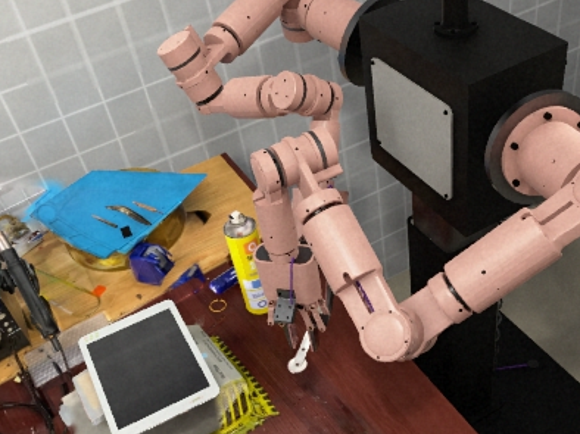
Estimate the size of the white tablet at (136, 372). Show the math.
Real size ≈ 17.5 cm
Endpoints: (95, 392), (196, 346)
Apparent size = sqrt((196 - 95)^2 + (392 - 346)^2) = 111 px
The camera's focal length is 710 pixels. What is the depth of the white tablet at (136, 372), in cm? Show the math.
Depth = focal length * real size / apparent size = 710 * 17.5 / 111 = 111.9 cm
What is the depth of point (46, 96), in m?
1.577
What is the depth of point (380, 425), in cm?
123.4
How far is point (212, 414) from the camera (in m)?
1.234
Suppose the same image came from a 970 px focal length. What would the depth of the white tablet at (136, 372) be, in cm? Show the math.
Depth = focal length * real size / apparent size = 970 * 17.5 / 111 = 152.9 cm
